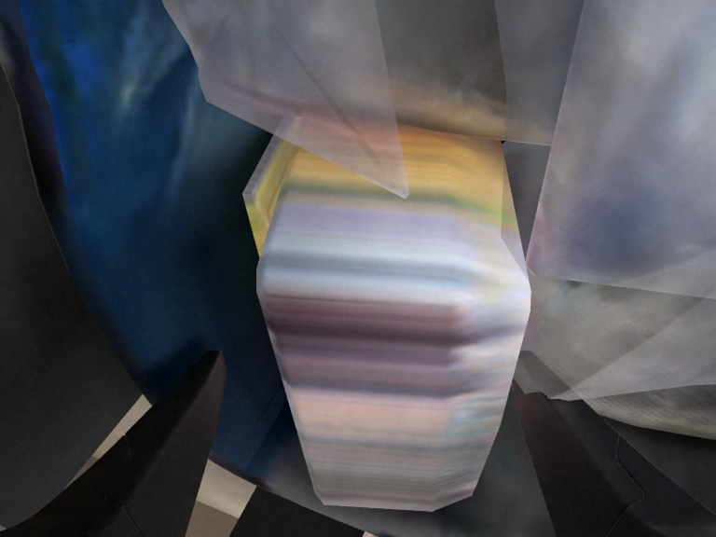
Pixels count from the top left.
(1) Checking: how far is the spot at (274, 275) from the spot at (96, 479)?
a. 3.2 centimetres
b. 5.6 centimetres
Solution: b
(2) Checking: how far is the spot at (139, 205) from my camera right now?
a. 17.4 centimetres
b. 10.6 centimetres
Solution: b
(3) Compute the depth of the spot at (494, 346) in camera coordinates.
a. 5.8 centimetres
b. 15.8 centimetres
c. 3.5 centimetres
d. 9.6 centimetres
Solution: d
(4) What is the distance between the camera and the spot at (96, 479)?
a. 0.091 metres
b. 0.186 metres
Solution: a
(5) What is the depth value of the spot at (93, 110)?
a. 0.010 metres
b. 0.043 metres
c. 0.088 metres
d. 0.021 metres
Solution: c
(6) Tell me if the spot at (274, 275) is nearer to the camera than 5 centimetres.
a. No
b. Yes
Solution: a
